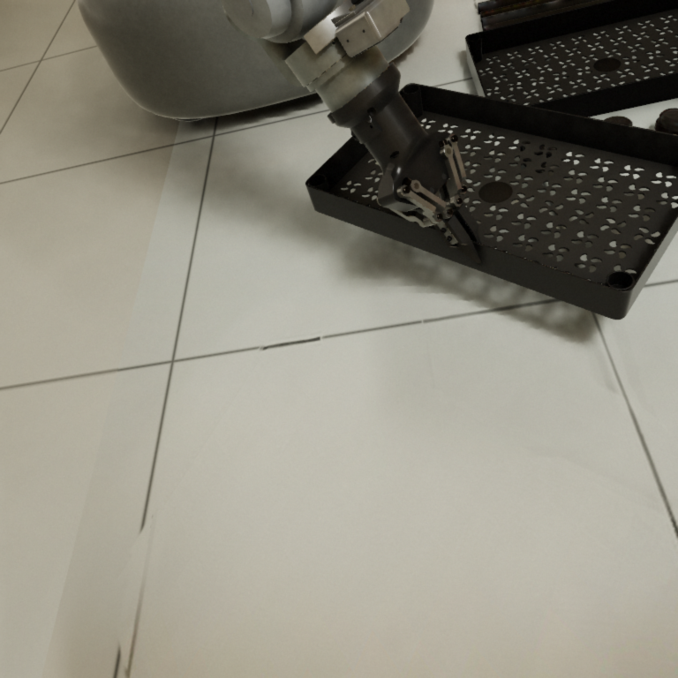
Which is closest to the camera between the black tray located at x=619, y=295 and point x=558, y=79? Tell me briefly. That would be the black tray located at x=619, y=295.
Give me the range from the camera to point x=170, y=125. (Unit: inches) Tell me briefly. About 40.4 in from the camera.
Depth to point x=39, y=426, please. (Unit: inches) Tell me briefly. 26.9 in, roughly.
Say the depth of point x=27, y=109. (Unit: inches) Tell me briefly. Its depth is about 47.1 in.
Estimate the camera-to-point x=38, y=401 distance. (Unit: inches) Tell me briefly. I'd say 27.9 in.
